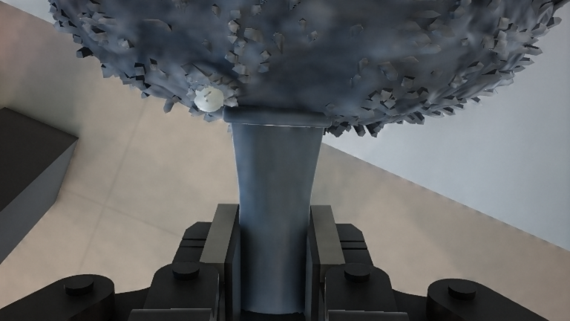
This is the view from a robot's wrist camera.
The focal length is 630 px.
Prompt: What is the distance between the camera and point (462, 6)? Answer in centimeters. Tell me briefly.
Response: Somewhere near 10.8 centimetres.

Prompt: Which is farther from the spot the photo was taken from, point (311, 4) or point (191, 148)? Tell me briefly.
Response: I think point (191, 148).

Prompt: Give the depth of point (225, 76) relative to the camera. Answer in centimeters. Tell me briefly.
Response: Depth: 12.2 centimetres.

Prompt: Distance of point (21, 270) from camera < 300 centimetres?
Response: yep

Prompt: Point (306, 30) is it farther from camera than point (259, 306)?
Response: nope

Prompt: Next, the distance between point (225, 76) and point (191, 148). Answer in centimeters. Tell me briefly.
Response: Approximately 105.4 centimetres.

